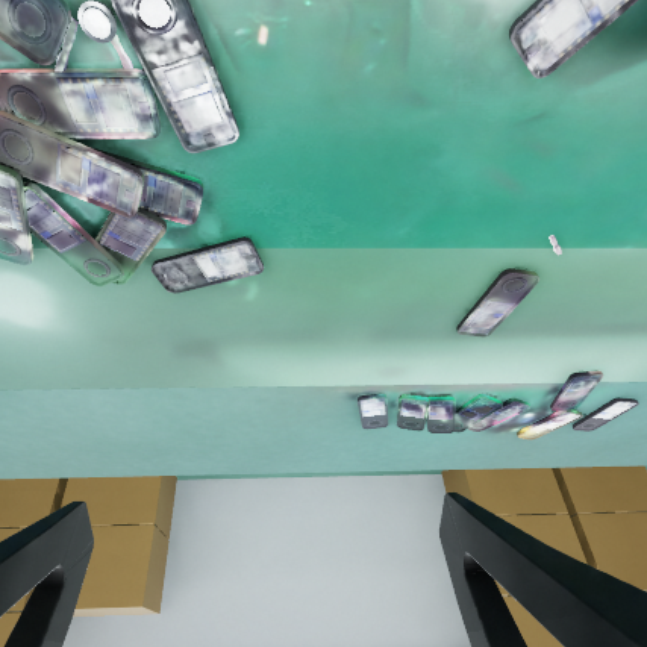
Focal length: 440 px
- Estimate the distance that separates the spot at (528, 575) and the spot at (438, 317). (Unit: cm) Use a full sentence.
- Measured in 3D, the distance from the spot at (528, 575) to the spot at (438, 317) is 50.1 cm.
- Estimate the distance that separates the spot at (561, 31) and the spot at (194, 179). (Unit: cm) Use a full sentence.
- Measured in 3D, the distance from the spot at (561, 31) to the spot at (194, 179) is 28.4 cm.
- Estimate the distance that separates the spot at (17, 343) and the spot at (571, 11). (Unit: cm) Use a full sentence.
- Measured in 3D, the distance from the spot at (17, 343) to the spot at (571, 11) is 64.0 cm.
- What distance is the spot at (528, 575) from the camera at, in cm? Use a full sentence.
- The spot at (528, 575) lies at roughly 7.6 cm from the camera.
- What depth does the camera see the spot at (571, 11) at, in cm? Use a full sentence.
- From the viewpoint of this photo, the spot at (571, 11) is 30.9 cm away.
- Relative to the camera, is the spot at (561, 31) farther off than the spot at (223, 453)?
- No.
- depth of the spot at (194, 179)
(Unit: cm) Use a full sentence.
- The spot at (194, 179) appears at a camera distance of 38.1 cm.
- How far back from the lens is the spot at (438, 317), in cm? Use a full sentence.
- The estimated depth of the spot at (438, 317) from the camera is 56.3 cm.
